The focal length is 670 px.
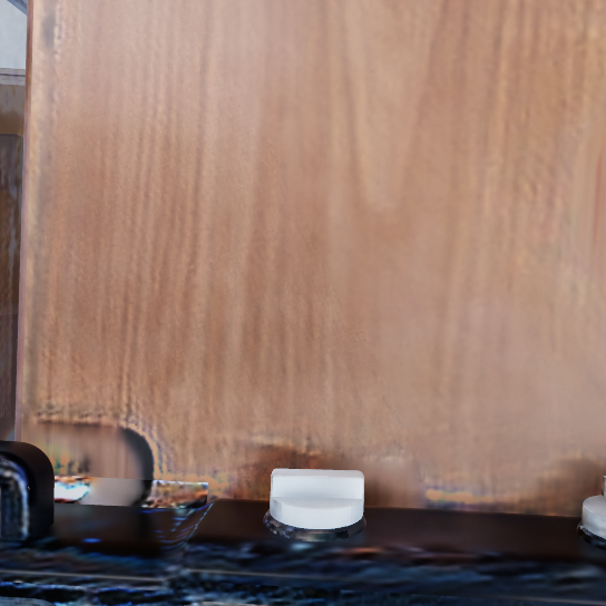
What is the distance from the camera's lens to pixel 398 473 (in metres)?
0.22

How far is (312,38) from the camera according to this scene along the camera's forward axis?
21.3cm

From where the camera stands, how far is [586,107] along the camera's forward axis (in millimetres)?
206

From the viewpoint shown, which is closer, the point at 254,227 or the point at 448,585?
the point at 448,585

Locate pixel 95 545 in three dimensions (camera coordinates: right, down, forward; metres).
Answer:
(-0.058, 0.068, 0.190)

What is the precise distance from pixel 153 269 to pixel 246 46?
77mm

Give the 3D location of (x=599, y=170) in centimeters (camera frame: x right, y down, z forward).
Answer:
(9.3, -4.1, 20.7)

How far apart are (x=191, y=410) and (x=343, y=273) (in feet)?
0.22

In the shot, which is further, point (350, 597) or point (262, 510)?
point (262, 510)

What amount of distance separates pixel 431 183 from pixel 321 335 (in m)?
0.06

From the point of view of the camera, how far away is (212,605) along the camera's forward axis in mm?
179

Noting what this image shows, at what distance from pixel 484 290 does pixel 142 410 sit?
118 millimetres

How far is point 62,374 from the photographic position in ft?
0.74

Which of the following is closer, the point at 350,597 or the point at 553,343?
the point at 350,597

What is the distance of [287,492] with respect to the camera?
19.7 centimetres

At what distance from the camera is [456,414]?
8.42 inches

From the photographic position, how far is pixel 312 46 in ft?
0.70

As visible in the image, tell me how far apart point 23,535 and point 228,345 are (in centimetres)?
8.0

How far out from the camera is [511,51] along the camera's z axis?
0.21m

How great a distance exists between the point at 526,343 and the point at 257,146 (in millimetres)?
106

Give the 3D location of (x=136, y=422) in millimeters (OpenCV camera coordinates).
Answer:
(-55, 39, 224)
